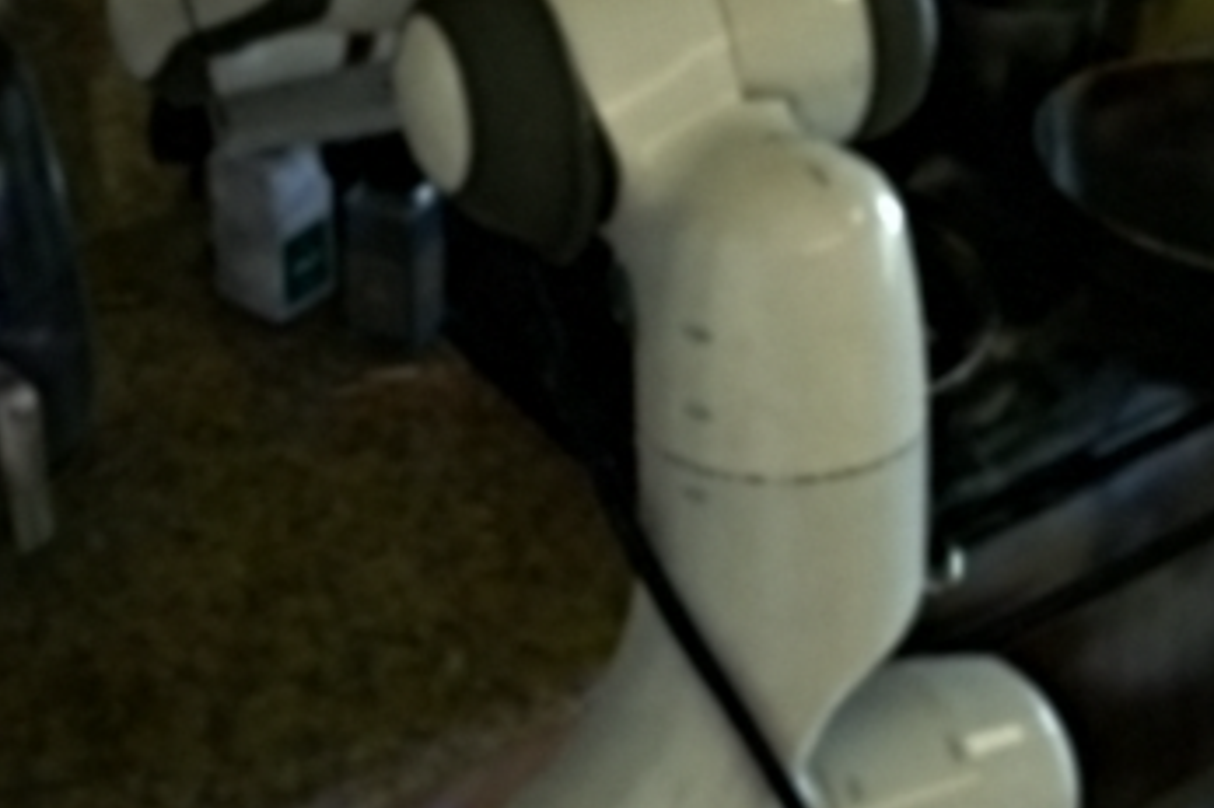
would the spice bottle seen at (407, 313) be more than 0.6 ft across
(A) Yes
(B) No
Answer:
B
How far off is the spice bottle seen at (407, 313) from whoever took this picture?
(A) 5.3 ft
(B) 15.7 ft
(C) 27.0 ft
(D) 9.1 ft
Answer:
A
